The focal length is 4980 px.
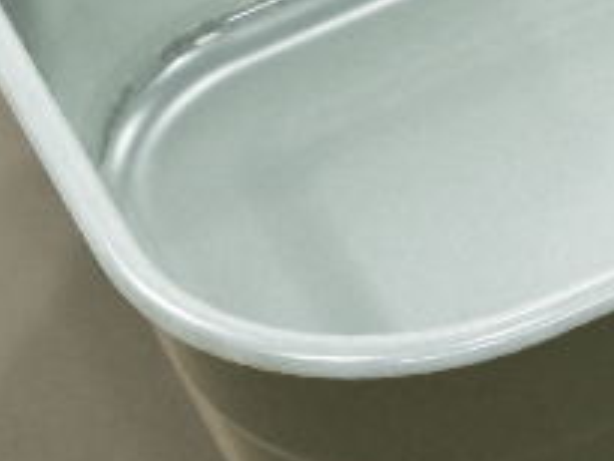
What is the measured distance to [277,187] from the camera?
0.504m

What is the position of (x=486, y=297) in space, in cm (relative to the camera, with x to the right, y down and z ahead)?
(1.7, 0.7, 48.4)

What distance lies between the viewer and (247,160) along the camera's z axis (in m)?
0.508

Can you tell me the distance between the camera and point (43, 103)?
428 millimetres

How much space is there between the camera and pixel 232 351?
402mm

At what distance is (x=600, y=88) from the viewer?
0.503 m

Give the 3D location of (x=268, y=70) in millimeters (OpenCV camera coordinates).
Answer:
(-4, -17, 518)

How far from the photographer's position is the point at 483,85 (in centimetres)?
50.7

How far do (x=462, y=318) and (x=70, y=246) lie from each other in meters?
0.046

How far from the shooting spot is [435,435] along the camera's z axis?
0.407 m

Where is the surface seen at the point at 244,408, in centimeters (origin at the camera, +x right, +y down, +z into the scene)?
(-0.5, 1.5, 41.5)

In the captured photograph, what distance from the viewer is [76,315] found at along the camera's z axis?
49.8cm

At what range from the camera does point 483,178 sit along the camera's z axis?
1.631ft
